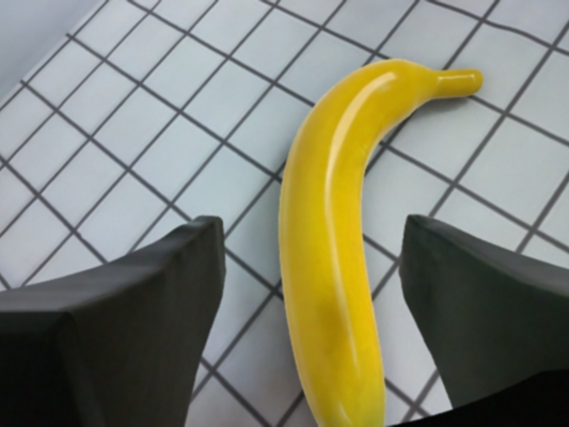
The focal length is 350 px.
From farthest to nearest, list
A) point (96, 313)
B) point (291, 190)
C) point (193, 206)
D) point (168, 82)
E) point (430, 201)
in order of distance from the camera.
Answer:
point (168, 82), point (193, 206), point (430, 201), point (291, 190), point (96, 313)

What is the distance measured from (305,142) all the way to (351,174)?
0.024 m

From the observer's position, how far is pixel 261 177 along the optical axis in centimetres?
19.3

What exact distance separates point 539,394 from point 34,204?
0.864ft

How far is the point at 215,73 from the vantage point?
0.728 ft

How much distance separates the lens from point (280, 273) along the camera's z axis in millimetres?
174

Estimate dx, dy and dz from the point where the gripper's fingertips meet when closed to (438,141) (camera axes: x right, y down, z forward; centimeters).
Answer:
(7.1, -4.6, 7.1)

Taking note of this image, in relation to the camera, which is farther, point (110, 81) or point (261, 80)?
point (110, 81)

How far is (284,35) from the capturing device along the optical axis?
220 mm

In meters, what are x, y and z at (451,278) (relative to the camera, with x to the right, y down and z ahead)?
(0.036, 0.014, 0.075)

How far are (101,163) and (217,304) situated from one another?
163mm

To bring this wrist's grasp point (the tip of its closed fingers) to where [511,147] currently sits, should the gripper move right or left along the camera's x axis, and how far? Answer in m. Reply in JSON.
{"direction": "right", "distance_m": 0.104}

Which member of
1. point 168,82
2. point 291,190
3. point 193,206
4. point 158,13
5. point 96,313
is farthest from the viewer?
point 158,13

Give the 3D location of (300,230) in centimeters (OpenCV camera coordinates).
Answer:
(0.6, 0.7, 13.8)

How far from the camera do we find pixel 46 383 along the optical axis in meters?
0.034

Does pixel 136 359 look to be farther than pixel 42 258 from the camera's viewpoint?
No

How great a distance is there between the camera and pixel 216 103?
0.705 ft

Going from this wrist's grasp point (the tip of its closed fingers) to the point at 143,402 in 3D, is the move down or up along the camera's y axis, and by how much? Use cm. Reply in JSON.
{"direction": "down", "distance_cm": 2.0}

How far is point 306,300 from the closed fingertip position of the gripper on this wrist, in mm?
35

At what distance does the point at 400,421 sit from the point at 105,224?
0.183 metres

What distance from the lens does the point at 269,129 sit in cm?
20.1

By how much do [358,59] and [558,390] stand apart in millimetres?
216

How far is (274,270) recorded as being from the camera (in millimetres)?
175

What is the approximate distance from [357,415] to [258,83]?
181 mm

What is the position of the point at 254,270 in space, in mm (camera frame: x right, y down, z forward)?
(-15, 29, 177)

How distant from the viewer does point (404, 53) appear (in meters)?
0.199
